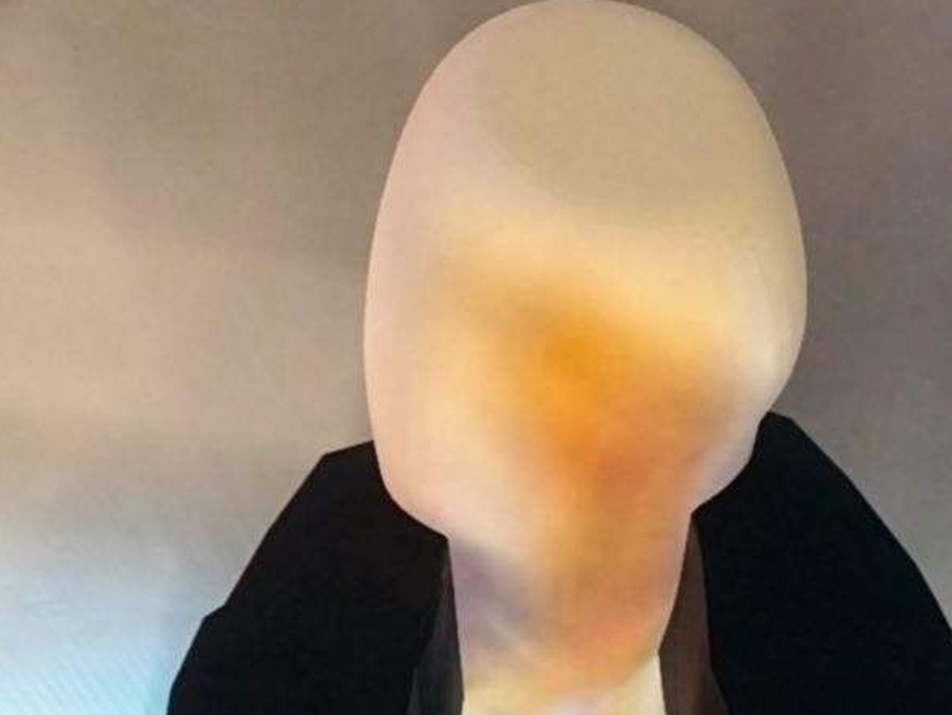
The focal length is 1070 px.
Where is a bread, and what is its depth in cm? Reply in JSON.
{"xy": [561, 433], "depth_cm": 7.3}
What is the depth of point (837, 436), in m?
0.20
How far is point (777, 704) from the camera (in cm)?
6.9
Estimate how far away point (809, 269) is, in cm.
17.5
